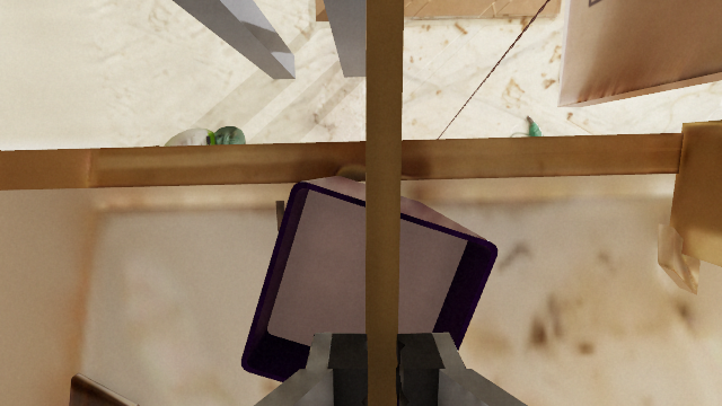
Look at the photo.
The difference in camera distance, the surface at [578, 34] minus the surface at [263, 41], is -45.5 inches.
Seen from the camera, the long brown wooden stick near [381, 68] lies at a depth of 3.2 inches.
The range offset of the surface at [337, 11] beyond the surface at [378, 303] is 39.9 inches.
